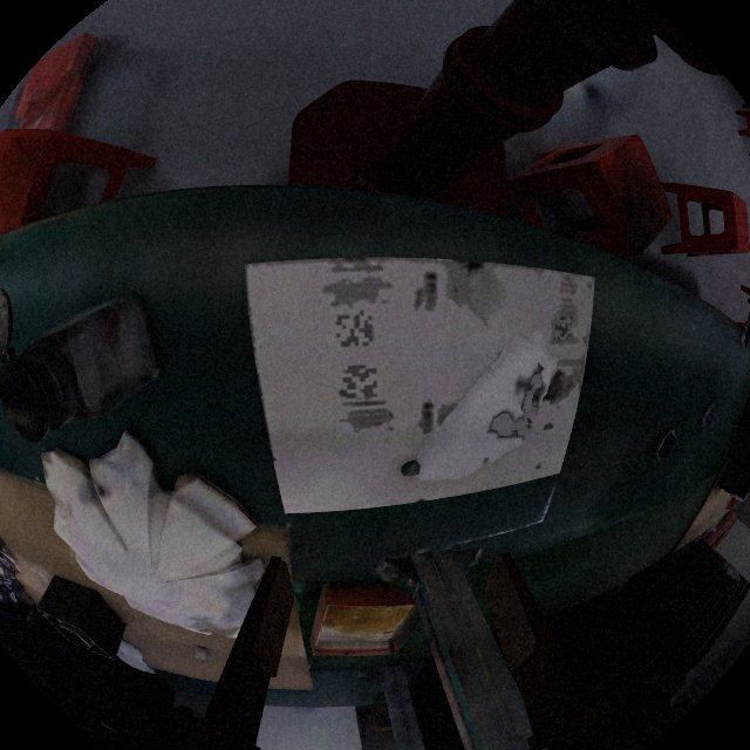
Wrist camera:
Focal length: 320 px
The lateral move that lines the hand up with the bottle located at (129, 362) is 6 inches to the left.
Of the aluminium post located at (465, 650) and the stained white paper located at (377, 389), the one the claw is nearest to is the stained white paper.
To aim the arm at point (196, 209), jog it 5 inches to the left and 6 inches up.
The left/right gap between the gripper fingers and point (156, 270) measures 6 inches to the left.
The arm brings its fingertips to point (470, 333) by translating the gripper 2 inches to the right, 3 inches up and 5 inches forward.
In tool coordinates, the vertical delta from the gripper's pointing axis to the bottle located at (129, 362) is 3 inches up.
